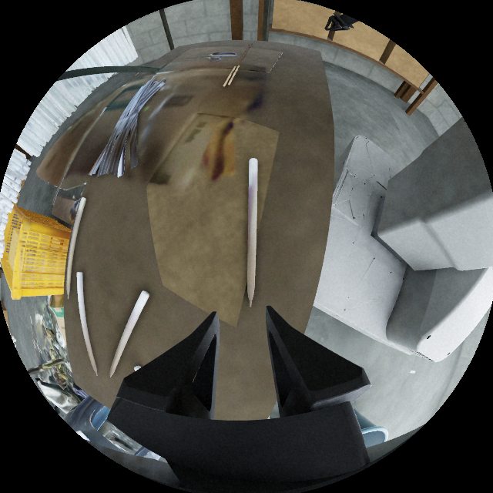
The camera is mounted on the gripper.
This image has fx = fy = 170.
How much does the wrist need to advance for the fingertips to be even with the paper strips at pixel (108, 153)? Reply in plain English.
0.216 metres.
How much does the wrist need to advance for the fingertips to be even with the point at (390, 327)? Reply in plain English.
0.088 metres.
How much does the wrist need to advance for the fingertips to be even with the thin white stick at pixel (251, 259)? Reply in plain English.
0.098 metres.
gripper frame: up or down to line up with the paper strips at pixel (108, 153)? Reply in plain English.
Move the gripper up.
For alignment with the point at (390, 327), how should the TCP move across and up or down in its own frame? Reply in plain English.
Shift 0.330 metres right and 0.186 metres down.
